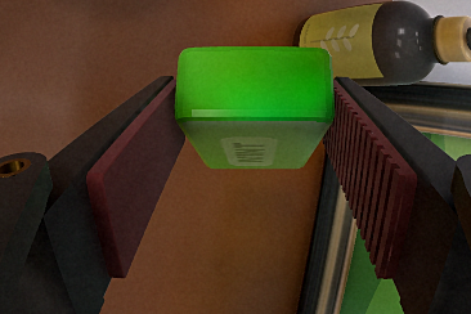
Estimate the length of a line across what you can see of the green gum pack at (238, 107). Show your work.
Actual span ≈ 4.4 cm
Edges: (175, 107), (334, 107)
Span in pixels = 334 - 175 = 159 px
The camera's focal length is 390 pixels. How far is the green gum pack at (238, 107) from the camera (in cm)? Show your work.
Depth = focal length · actual span / span in pixels = 390 · 4.4 / 159 = 10.8 cm
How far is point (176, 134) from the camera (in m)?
0.113
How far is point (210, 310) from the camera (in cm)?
36.3
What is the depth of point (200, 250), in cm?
34.7
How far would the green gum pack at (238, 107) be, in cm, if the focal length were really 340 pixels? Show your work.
Depth = focal length · actual span / span in pixels = 340 · 4.4 / 159 = 9.4 cm
